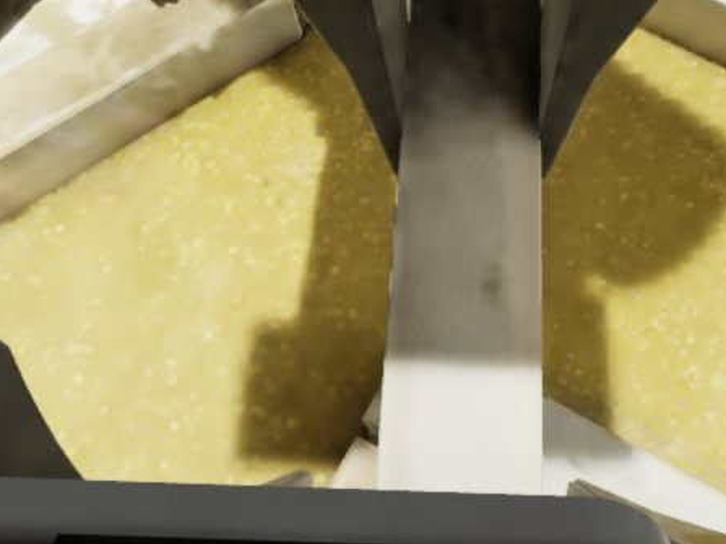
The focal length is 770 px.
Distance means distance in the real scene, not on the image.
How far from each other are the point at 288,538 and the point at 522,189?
0.356 ft

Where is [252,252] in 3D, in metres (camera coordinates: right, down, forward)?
(-0.032, -0.007, 0.239)

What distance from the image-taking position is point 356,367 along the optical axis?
0.736 ft

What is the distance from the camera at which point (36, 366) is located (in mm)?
235

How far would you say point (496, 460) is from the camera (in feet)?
0.42

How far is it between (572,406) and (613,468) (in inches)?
1.20

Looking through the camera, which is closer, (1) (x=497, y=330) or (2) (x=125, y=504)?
(2) (x=125, y=504)

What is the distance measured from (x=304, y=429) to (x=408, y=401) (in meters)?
0.09

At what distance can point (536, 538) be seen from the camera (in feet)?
0.12

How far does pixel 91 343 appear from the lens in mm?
235

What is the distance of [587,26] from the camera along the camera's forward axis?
107 mm

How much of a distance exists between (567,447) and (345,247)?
87mm

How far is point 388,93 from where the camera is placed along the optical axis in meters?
0.13

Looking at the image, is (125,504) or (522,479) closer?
(125,504)

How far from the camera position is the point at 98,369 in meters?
0.23

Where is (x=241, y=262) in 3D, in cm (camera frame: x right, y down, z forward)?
(-3.5, -0.4, 23.8)

